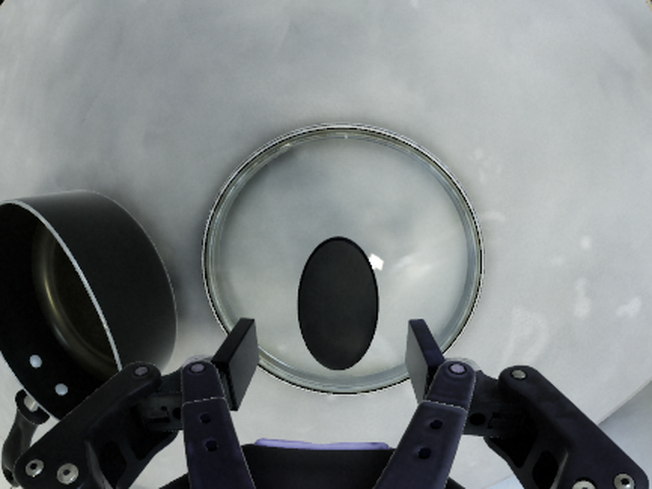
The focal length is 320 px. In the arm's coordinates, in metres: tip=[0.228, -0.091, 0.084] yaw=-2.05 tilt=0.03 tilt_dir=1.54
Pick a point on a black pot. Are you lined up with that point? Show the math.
Black pot: pixel (47, 315)
Going straight down, the gripper lands at: (335, 305)
Error right in the image: about -0.263 m
Error up in the image: about -0.035 m
Image right, in the arm's axes = (cos(yaw), sin(yaw)) = (cos(-2.05), sin(-2.05)) = (-0.461, -0.887)
Image up, in the arm's axes = (-sin(yaw), cos(yaw)) = (0.887, -0.461)
Move = error right * image right + error up * image up = -0.263 * (-0.461, -0.887) + (-0.035) * (0.887, -0.461) = (0.090, 0.249) m
Target = tip + move = (0.228, -0.091) + (0.090, 0.249) = (0.318, 0.158) m
Distance to move = sqrt(0.090^2 + 0.249^2) = 0.265 m
Lined up (within 0.02 m)? 0.265 >= 0.02, so no
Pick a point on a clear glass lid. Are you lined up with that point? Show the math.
Clear glass lid: pixel (283, 262)
Going straight down, the gripper lands at: (335, 305)
Error right in the image: about -0.028 m
Error up in the image: about 0.023 m
Image right, in the arm's axes = (cos(yaw), sin(yaw)) = (cos(-2.05), sin(-2.05)) = (-0.461, -0.887)
Image up, in the arm's axes = (-sin(yaw), cos(yaw)) = (0.887, -0.461)
Move = error right * image right + error up * image up = -0.028 * (-0.461, -0.887) + 0.023 * (0.887, -0.461) = (0.033, 0.014) m
Target = tip + move = (0.228, -0.091) + (0.033, 0.014) = (0.261, -0.077) m
Distance to move = sqrt(0.033^2 + 0.014^2) = 0.036 m
Lined up (within 0.02 m)? 0.036 >= 0.02, so no
